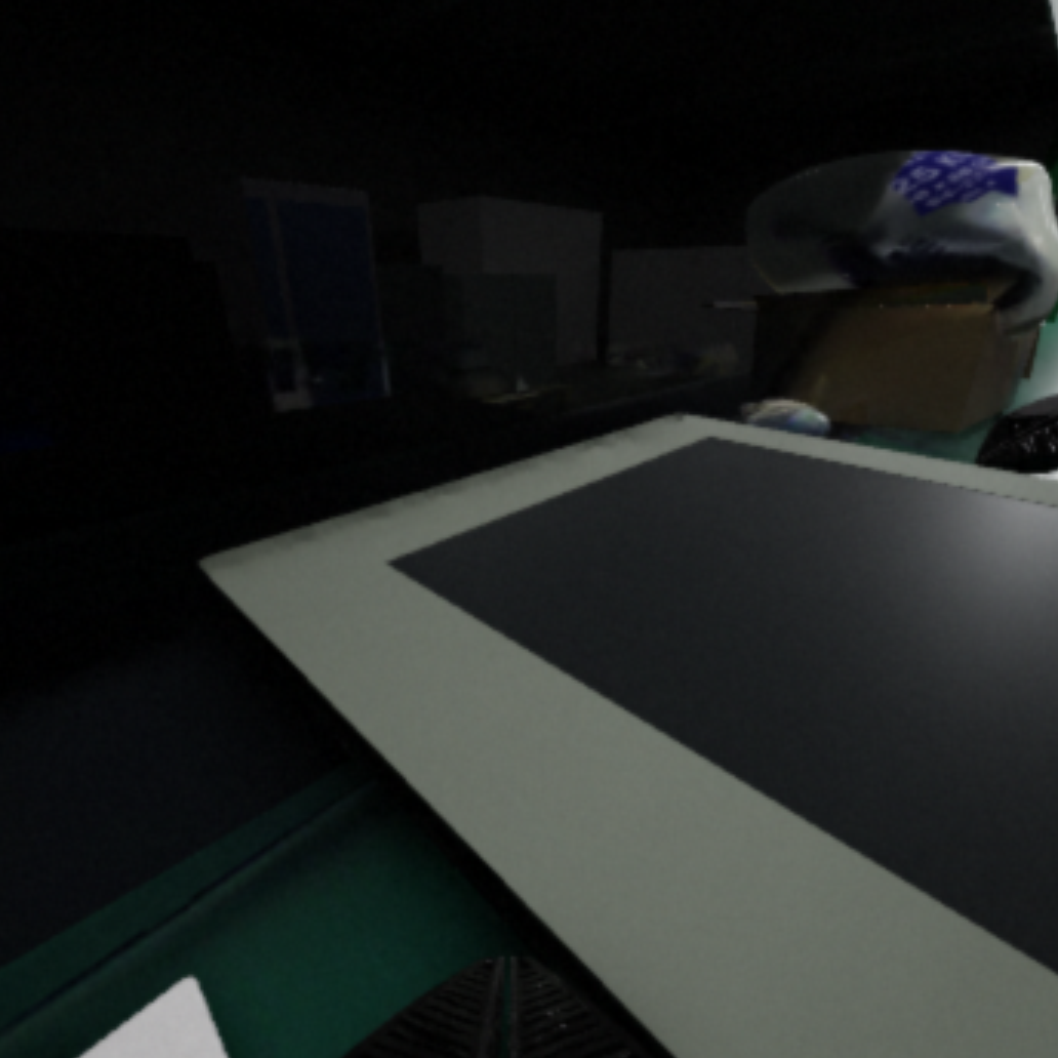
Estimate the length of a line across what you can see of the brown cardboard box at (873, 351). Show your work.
Real size ≈ 17.9 cm
Edges: (870, 286), (877, 423)
Size in the image = √((877 − 870)² + (423 − 286)²) = 137 px
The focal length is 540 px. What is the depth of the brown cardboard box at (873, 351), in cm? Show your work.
Distance from the camera = focal length × real size / size in the image = 540 × 17.9 / 137 = 70.6 cm
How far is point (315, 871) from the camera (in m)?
0.18
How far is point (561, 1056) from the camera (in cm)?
9.5
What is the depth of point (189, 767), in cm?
24.4
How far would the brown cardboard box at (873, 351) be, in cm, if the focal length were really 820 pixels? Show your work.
Distance from the camera = focal length × real size / size in the image = 820 × 17.9 / 137 = 107.1 cm
